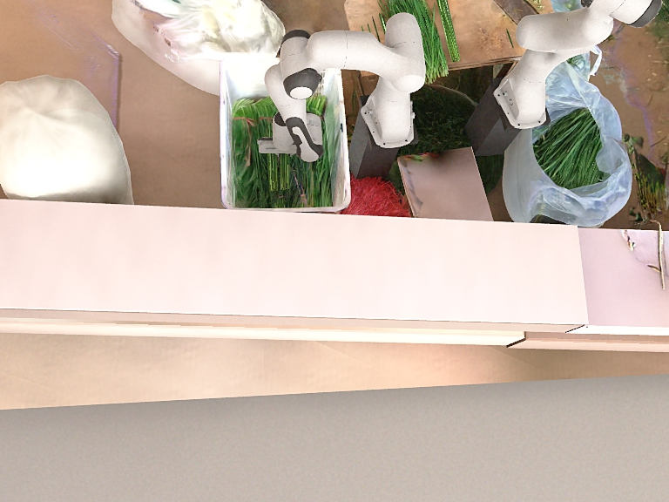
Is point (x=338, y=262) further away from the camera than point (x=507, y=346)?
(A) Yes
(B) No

(B)

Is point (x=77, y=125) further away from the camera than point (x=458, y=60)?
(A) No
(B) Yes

(A)

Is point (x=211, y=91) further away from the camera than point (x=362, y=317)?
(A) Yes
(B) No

(A)

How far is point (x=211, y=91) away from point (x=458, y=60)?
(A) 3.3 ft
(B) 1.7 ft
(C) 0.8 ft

(A)

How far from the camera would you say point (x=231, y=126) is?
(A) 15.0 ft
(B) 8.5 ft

(B)

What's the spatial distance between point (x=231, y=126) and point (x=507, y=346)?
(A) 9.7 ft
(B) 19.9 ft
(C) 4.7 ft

(C)

